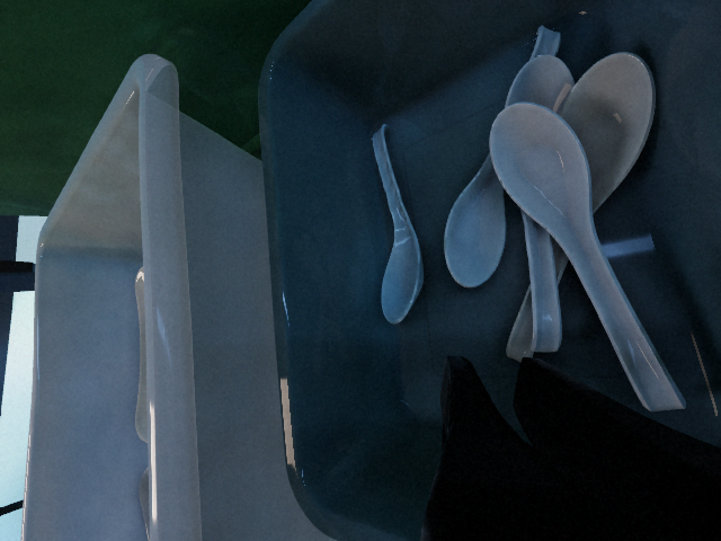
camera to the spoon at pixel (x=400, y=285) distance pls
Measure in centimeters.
23.1 centimeters.
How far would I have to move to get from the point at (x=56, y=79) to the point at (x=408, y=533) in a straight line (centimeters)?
41.9 centimeters.
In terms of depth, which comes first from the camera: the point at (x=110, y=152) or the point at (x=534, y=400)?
The point at (x=534, y=400).
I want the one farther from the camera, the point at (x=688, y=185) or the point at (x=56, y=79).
The point at (x=56, y=79).
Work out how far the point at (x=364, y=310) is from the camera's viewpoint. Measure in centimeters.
22.5 centimeters.
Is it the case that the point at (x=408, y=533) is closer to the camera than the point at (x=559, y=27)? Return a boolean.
True
